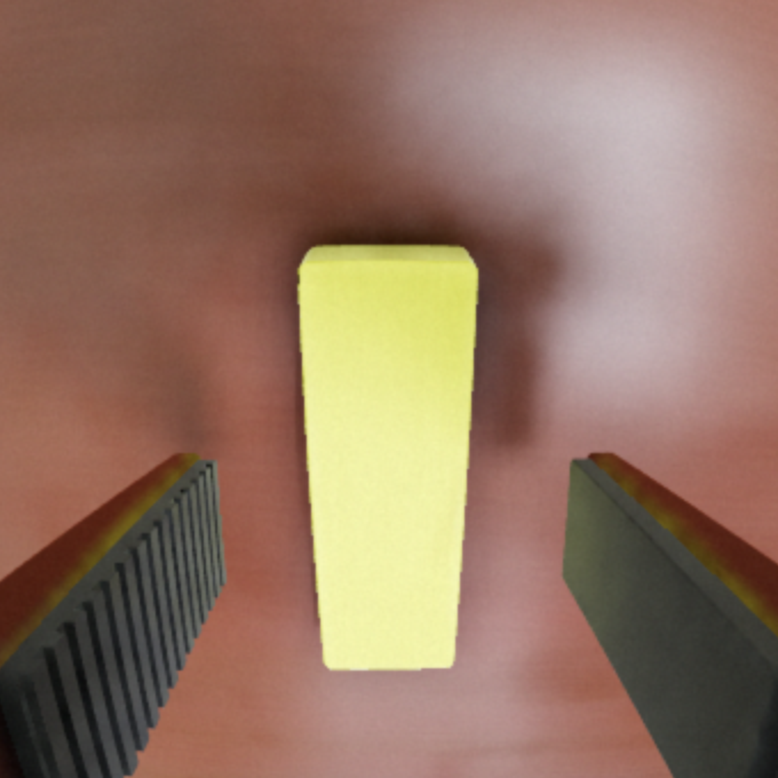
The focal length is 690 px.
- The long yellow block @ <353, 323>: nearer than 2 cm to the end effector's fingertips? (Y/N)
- N.
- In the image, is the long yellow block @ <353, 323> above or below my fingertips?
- Above.
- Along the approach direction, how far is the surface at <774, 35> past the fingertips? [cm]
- Approx. 0.7 cm.
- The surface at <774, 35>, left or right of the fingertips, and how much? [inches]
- 2.7 in right.
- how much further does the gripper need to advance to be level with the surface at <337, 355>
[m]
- Approx. 0.008 m.
